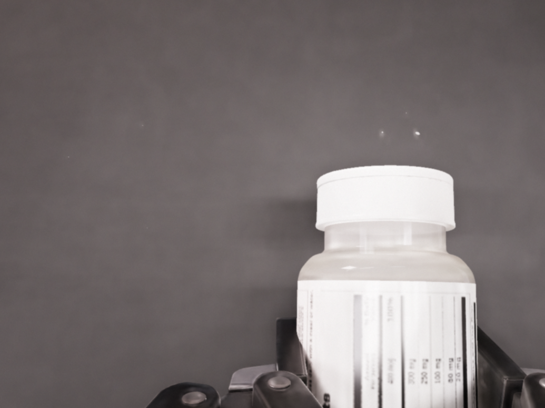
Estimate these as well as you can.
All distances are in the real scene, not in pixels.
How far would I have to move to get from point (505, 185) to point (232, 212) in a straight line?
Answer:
It comes to 0.100 m.
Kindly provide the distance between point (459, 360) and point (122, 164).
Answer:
Roughly 0.128 m in a straight line.
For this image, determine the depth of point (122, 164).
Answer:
Its depth is about 0.190 m.
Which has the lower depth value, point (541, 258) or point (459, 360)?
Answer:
Point (459, 360) is the nearer one.
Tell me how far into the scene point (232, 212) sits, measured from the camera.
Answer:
Depth: 0.188 m.
